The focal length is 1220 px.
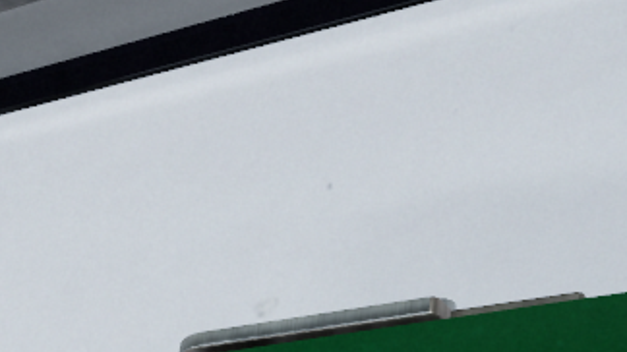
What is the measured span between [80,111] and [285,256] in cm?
13.8

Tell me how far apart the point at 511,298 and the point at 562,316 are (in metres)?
0.092

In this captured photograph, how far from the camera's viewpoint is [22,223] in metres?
0.486

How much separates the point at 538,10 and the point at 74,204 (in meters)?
0.192

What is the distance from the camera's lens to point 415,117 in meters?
0.408

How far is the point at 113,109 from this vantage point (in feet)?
1.618

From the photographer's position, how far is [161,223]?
44.6 centimetres

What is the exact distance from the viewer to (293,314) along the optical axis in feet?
1.288

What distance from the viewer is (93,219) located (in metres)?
0.466

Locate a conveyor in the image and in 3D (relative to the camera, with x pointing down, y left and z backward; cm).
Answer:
[192,349], at (4.4, 3.0, -31.0)

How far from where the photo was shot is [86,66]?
1.751 feet

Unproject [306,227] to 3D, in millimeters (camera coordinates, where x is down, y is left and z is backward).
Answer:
(17, 2, -408)

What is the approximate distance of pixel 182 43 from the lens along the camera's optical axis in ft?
1.666

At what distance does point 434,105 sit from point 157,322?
0.119 metres

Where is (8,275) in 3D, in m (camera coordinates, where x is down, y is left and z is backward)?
(0.038, 0.114, -0.475)
